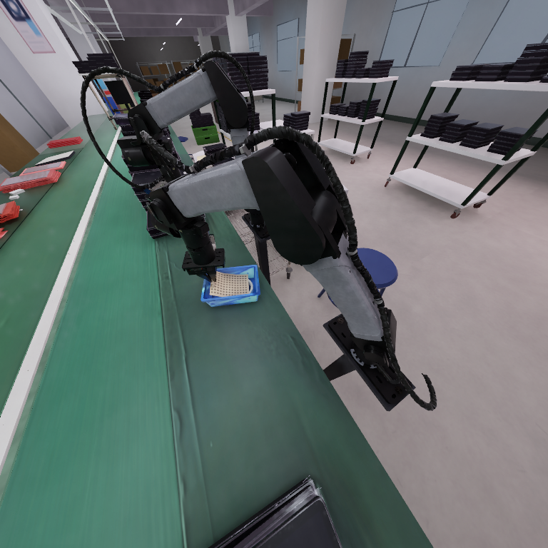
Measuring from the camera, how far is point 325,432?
0.34 metres

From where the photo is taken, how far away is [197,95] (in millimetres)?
408

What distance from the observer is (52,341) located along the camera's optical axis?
0.47 meters

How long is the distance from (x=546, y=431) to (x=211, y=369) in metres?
1.69

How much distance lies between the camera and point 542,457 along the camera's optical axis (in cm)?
77.2

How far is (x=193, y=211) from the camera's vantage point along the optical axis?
0.867 ft

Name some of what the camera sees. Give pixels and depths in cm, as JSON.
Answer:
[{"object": "small blue box", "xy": [230, 299], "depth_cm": 48.7}]

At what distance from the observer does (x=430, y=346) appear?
42.85 inches

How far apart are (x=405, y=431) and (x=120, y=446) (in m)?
1.22

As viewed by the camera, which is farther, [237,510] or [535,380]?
[535,380]

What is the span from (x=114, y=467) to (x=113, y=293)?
463 mm

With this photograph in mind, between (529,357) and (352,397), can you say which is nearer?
(352,397)

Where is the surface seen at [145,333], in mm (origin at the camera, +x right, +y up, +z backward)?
(-368, -171, -466)

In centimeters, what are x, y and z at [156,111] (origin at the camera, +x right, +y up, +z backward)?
(-30.2, 41.8, -41.8)

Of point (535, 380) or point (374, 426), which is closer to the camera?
point (374, 426)

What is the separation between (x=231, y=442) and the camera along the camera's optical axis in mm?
324

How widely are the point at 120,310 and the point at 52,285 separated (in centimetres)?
33.9

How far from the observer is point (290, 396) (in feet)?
1.22
